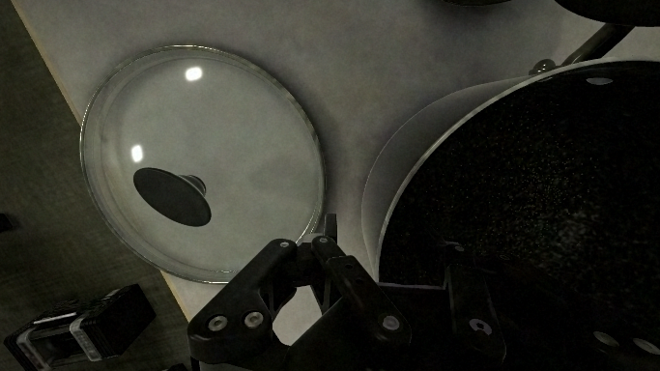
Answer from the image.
Give me the direct distance from the clear glass lid at pixel <188, 112> to the spot at pixel <42, 104>. Between the clear glass lid at pixel <188, 112> and the spot at pixel <42, 104>, the distance is 0.824 m.
Need depth of the spot at pixel <42, 104> from the camera. The distance from the camera to the spot at pixel <42, 104> is 0.666 m.
I want to know how far the spot at pixel <620, 275> is from the spot at pixel <449, 202>. The vector from the spot at pixel <620, 275> to the spot at pixel <449, 202> has a length of 0.141 m.
Can you tell me whether the spot at pixel <356, 2> or the spot at pixel <54, 234> is closer to the camera? Weighing the spot at pixel <356, 2> against the spot at pixel <54, 234> for camera distance, the nearer is the spot at pixel <356, 2>.
Looking at this photo, is the spot at pixel <620, 275> or the spot at pixel <90, 350> farther from where the picture was taken? Comparing the spot at pixel <90, 350> and the spot at pixel <620, 275>, the more distant object is the spot at pixel <90, 350>.
Does the clear glass lid at pixel <188, 112> fall at a range of less than 0.4 m from the camera? Yes or no? Yes.
I'd like the distance from the camera to the spot at pixel <26, 9>. The distance from the camera to the spot at pixel <26, 9> is 0.213 m.
